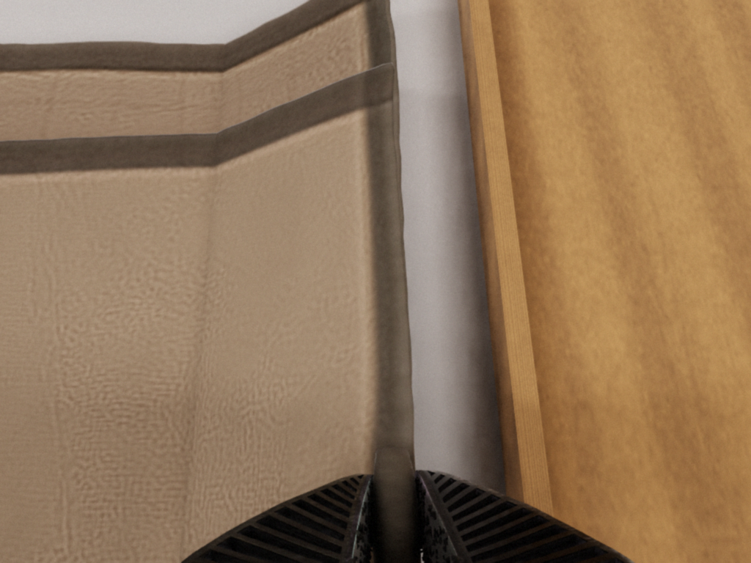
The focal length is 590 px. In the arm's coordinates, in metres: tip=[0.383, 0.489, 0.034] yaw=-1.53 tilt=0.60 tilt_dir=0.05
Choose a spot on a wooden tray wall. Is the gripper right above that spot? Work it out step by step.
Wooden tray wall: pixel (501, 221)
Spot straight below the gripper: (390, 507)
Offset right in the picture ~ 0.041 m
Offset up in the picture ~ 0.093 m
Picture right, in the arm's axes = (cos(yaw), sin(yaw)) = (cos(-1.53), sin(-1.53)) = (0.041, -0.999)
Picture up, in the arm's axes = (-sin(yaw), cos(yaw)) = (0.999, 0.041)
Move = offset right * picture right + offset up * picture up = 0.041 * (0.041, -0.999) + 0.093 * (0.999, 0.041) = (0.095, -0.037) m
Target = tip + move = (0.383, 0.489) + (0.095, -0.037) = (0.478, 0.452) m
Distance to move = sqrt(0.095**2 + (-0.037)**2) = 0.102 m
Lined up (within 0.02 m)? 0.102 >= 0.02, so no
